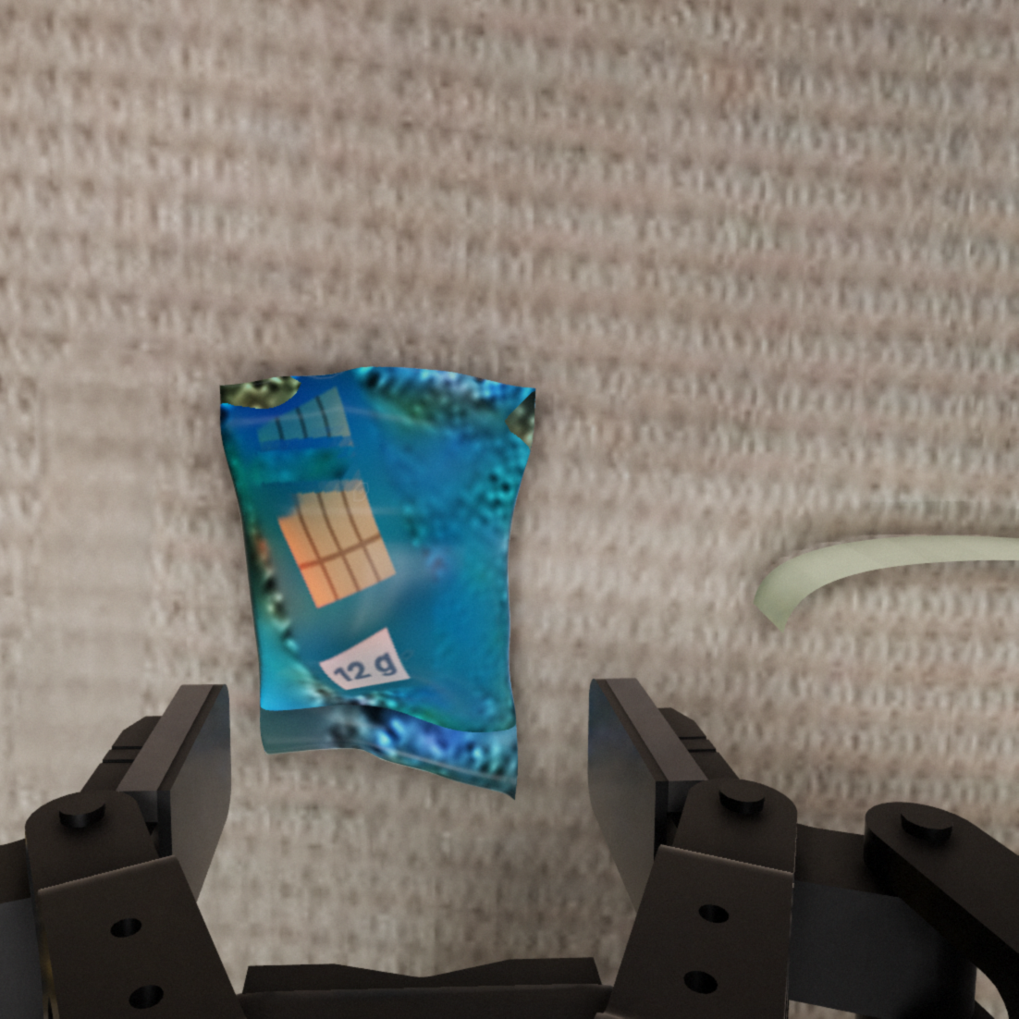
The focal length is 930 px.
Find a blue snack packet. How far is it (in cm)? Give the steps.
Position in the image: (317, 472)
Edge pixels: (360, 749), (378, 367)
Apparent size = √((378 - 360)² + (749 - 367)²) = 382 px
Actual size ≈ 8.3 cm
Depth = focal length × actual size / apparent size = 930 × 8.3 / 382 = 20.2 cm
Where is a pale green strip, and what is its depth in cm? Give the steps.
Position in the image: (826, 563)
Edge pixels: (755, 605), (977, 536)
Apparent size = √((977 - 755)² + (605 - 536)²) = 232 px
Actual size ≈ 5.3 cm
Depth = focal length × actual size / apparent size = 930 × 5.3 / 232 = 21.2 cm
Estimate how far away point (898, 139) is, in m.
0.202
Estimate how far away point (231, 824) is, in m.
0.214
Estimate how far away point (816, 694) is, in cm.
21.6
